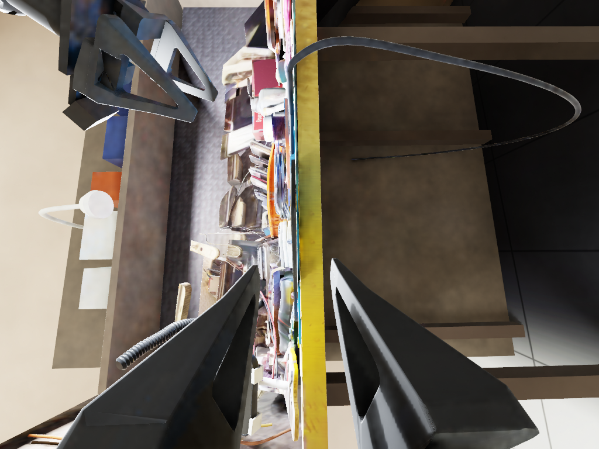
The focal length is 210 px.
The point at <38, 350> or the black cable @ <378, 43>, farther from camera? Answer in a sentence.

Checking the point at <38, 350> against the black cable @ <378, 43>, the farther from the camera turns out to be the point at <38, 350>.

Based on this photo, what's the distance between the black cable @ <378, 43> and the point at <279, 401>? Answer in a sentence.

A straight line from the black cable @ <378, 43> to the point at <279, 401> would be 58.2 centimeters long.

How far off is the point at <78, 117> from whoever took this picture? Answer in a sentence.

The z-distance from the camera to the point at <78, 117> is 22.9 centimeters.

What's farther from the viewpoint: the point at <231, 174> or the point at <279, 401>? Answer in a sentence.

Between the point at <231, 174> and the point at <279, 401>, the greater distance from the camera belongs to the point at <231, 174>.

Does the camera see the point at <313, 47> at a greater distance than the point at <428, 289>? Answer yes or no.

No

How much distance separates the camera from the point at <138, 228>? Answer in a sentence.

Looking through the camera, the point at <138, 228> is about 56.6 centimeters away.

